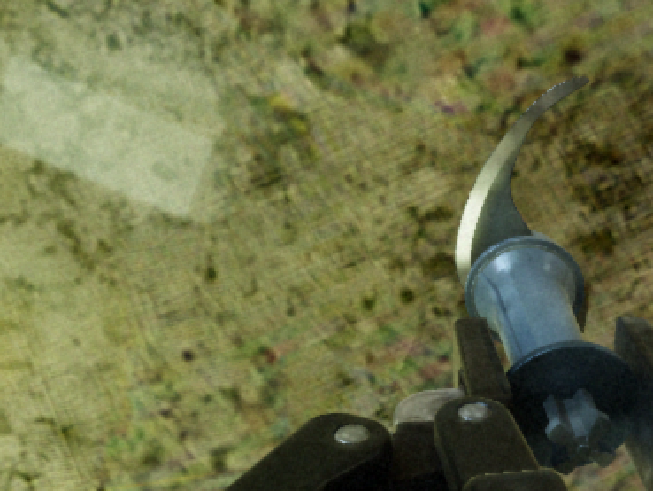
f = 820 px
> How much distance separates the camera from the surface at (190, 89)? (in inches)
It's 9.6 in away.
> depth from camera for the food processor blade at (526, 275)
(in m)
Somewhere near 0.180 m.
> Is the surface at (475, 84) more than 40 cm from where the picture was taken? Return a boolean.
false
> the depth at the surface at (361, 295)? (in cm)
26.6 cm, roughly.
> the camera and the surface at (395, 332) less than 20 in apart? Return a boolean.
true
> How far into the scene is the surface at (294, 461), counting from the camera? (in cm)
Approximately 11.0 cm.
